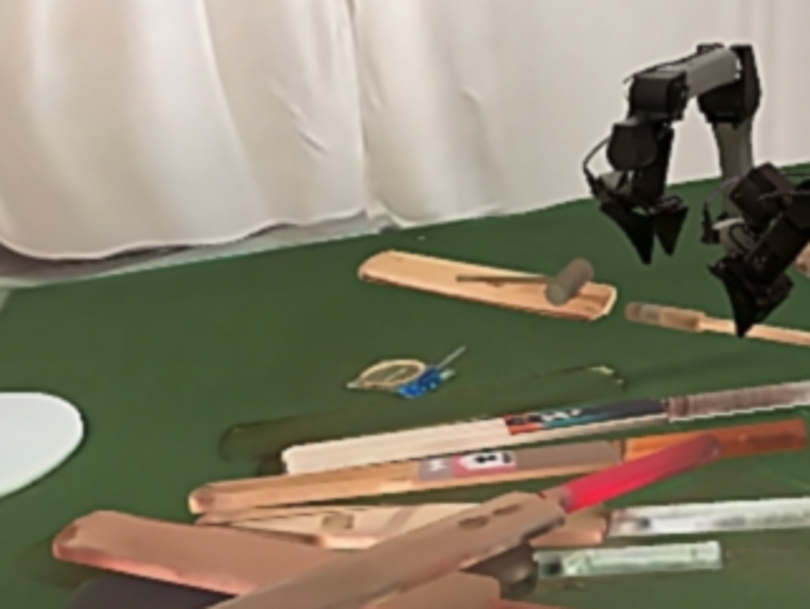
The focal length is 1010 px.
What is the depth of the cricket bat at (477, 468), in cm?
137.0
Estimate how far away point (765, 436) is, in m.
1.378
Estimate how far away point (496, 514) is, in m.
1.189
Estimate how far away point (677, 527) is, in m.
1.218
